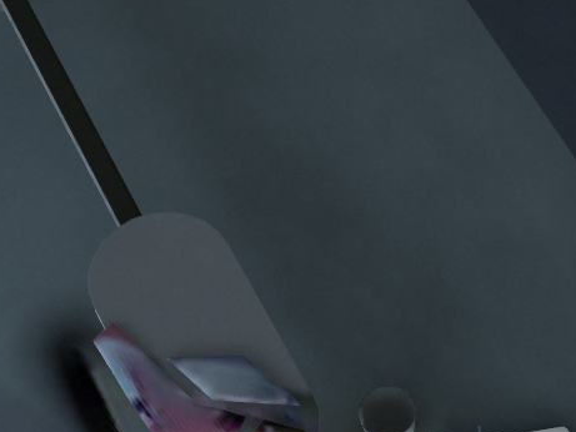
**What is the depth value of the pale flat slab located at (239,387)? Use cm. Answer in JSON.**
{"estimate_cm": 286}

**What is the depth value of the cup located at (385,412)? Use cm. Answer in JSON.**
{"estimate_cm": 297}

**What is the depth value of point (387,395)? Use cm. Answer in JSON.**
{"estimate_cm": 294}

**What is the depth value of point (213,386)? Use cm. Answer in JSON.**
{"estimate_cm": 287}

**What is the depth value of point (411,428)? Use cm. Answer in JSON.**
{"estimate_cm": 290}

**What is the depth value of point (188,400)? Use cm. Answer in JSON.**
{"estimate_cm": 287}

